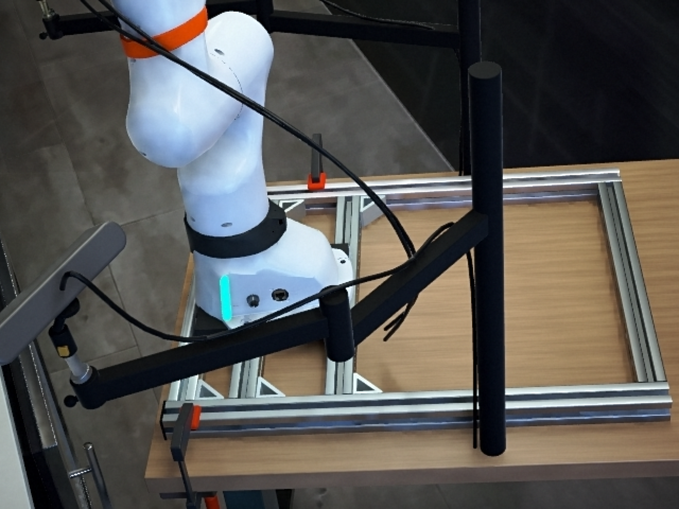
How far do you reckon the spot at 4,344 is from the appliance door at 38,410 (cm)?
Around 63 centimetres.
Depth of the appliance door at 38,410 from the viewer (cm)?
Around 160 centimetres.
In this picture, how far from the camera is the spot at 520,501 (cm)?
Around 242 centimetres.
